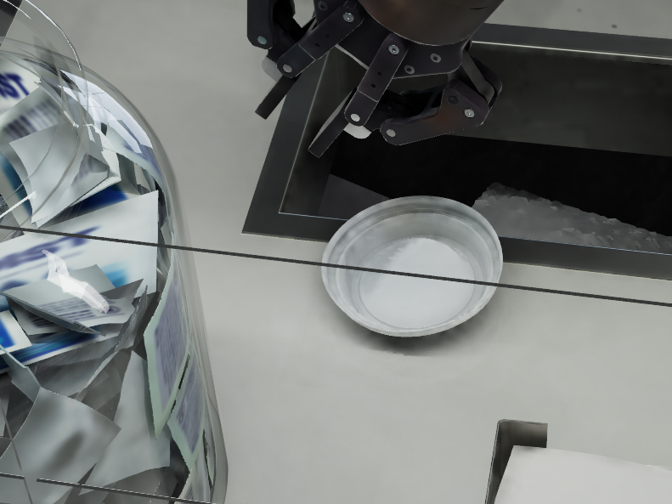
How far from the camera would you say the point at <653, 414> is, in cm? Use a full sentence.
The point at <653, 414> appears at a camera distance of 87.7 cm.

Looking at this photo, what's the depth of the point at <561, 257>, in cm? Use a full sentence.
The estimated depth of the point at <561, 257> from the camera is 94.7 cm.

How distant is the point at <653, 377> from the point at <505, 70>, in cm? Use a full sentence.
From the point at <505, 70> to the point at <653, 377> it is 25.7 cm.

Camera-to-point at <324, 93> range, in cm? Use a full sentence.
Relative to the camera, the point at <324, 93> sits at a depth of 106.3 cm.

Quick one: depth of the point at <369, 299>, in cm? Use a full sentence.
The photo places the point at <369, 299> at a depth of 93.2 cm.

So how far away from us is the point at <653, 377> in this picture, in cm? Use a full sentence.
From the viewpoint of this photo, the point at <653, 377> is 89.2 cm away.

